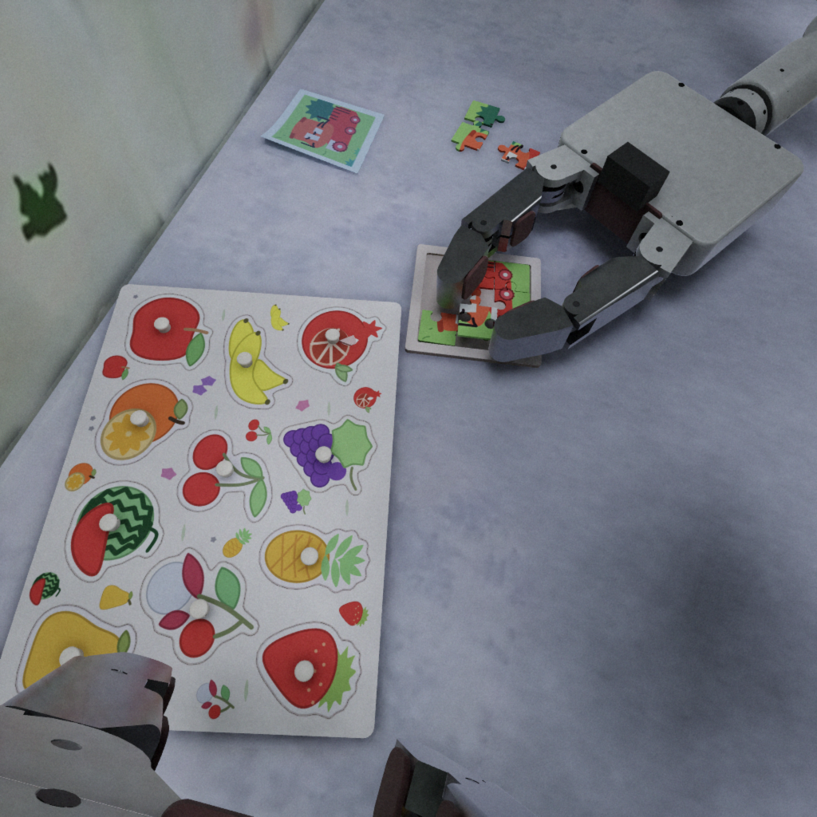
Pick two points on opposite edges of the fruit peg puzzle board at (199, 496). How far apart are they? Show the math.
Actual span: about 29.9 cm
Endpoints: (184, 730), (214, 290)
Span in the image = sqrt((214 - 184)^2 + (730 - 290)^2) = 441 px
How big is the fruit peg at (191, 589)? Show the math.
Actual span: about 6.2 cm
Endpoints: (174, 556), (220, 644)
Span in the image = sqrt((220 - 174)^2 + (644 - 556)^2) = 99 px
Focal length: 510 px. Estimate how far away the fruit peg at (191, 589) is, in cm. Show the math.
Depth = focal length * actual span / span in the image = 510 * 6.2 / 99 = 31.9 cm
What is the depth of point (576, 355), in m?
0.413
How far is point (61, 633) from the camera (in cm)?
30.3
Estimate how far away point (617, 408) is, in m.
0.395
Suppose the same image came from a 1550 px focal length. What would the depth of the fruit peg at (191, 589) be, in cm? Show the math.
Depth = focal length * actual span / span in the image = 1550 * 6.2 / 99 = 97.1 cm
